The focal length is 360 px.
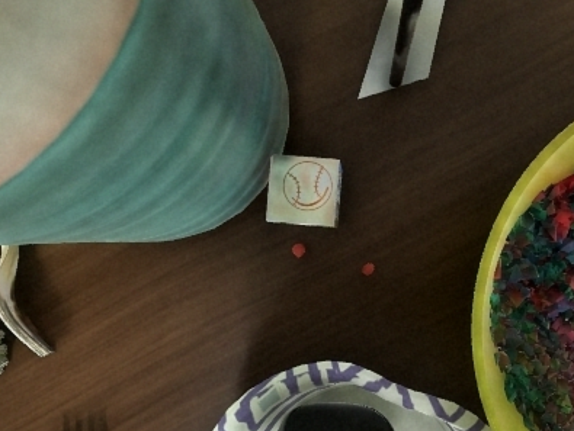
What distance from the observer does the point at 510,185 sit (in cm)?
16.6

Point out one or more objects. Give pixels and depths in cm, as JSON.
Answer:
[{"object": "small white block", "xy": [302, 196], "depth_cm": 15.7}]

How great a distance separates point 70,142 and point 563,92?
0.208 metres

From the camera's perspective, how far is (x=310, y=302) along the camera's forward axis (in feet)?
0.605

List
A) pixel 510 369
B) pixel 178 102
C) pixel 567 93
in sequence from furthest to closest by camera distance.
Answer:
pixel 567 93
pixel 510 369
pixel 178 102

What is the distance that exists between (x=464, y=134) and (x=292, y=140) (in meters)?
0.089

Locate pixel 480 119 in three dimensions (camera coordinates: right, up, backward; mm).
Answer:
(101, 50, -171)

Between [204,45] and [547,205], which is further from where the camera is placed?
[547,205]

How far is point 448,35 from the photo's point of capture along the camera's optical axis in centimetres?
17.6

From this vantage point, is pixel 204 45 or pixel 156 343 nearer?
pixel 204 45

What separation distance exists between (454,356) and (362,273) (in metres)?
0.064

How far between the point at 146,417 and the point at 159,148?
0.165m

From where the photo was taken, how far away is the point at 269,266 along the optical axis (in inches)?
7.46

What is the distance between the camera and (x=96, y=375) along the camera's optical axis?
205mm

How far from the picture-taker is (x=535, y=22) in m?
0.167

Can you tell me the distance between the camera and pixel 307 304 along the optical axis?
0.185 m

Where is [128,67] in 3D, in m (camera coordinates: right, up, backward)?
(-0.027, 0.027, -0.073)

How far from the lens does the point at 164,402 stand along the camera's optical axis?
19.7 cm
